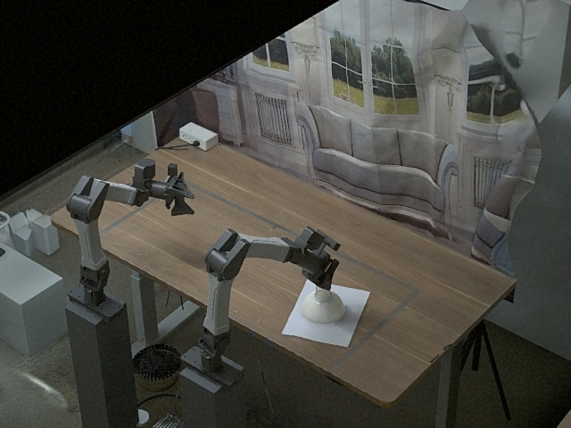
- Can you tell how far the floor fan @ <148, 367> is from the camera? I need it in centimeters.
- Roughly 496 centimeters.
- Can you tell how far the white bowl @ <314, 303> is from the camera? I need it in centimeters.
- Roughly 397 centimeters.
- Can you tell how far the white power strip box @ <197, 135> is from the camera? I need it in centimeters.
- Roughly 478 centimeters.
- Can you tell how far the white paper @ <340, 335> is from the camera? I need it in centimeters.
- Roughly 392 centimeters.
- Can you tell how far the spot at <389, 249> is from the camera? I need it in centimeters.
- Roughly 428 centimeters.
